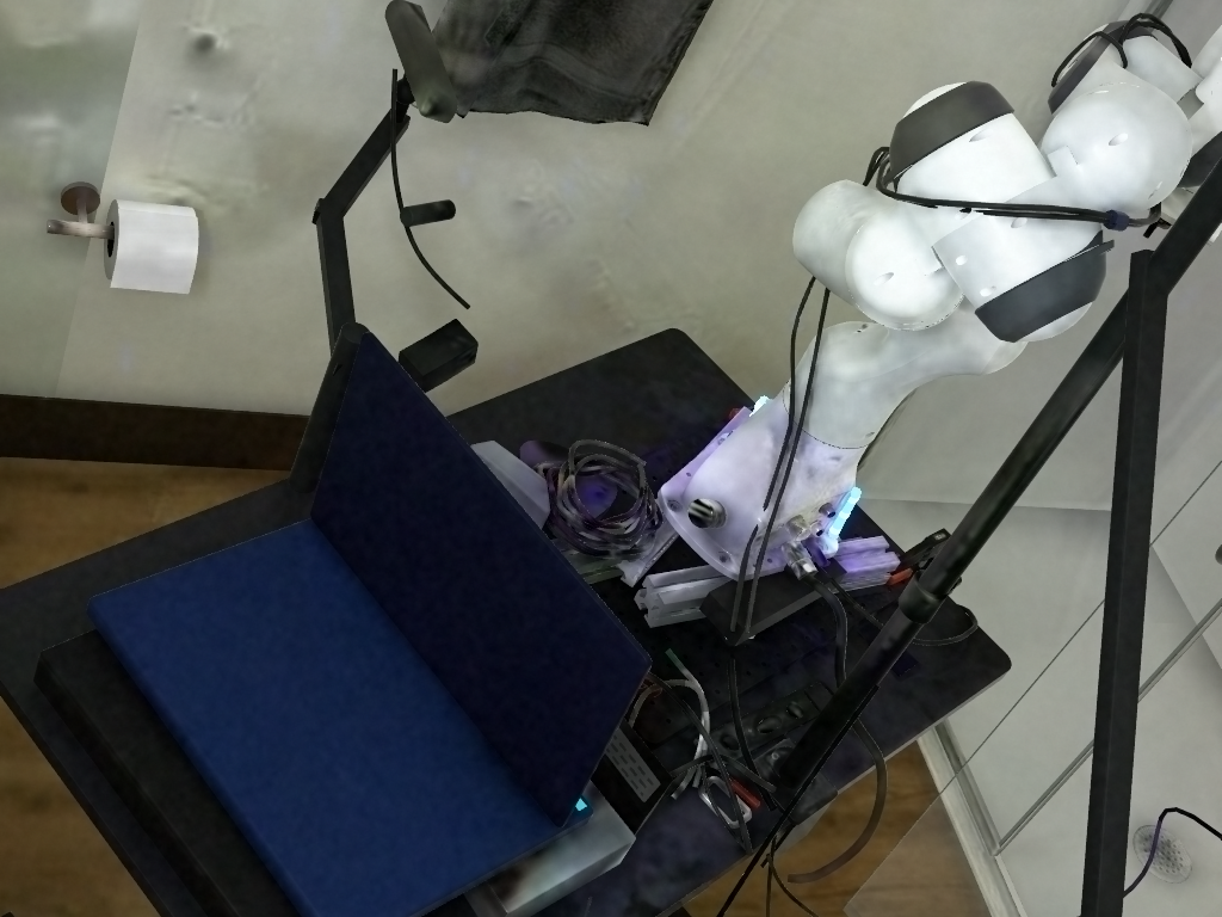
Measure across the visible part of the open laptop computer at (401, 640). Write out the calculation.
Physical size ≈ 35.6 cm
Opposite edges: (218, 798), (536, 525)
Size in pixels = √((536 - 218)² + (798 - 525)²) = 419 px
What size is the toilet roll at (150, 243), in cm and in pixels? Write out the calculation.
Physical size ≈ 11.4 cm
Opposite edges: (147, 289), (154, 203)
Size in pixels = √((154 - 147)² + (289 - 203)²) = 86 px
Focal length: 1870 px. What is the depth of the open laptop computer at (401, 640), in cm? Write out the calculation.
Distance = focal length × physical size / size in pixels = 1870 × 35.6 / 419 = 158.9 cm
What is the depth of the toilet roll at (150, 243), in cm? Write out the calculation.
Distance = focal length × physical size / size in pixels = 1870 × 11.4 / 86 = 247.9 cm
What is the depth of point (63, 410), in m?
2.746
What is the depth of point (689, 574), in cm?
196.7
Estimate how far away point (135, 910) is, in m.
2.365
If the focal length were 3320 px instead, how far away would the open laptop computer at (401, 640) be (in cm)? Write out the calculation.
Distance = focal length × physical size / size in pixels = 3320 × 35.6 / 419 = 282.1 cm
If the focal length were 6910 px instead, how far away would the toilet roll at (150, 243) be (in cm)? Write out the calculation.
Distance = focal length × physical size / size in pixels = 6910 × 11.4 / 86 = 916.0 cm
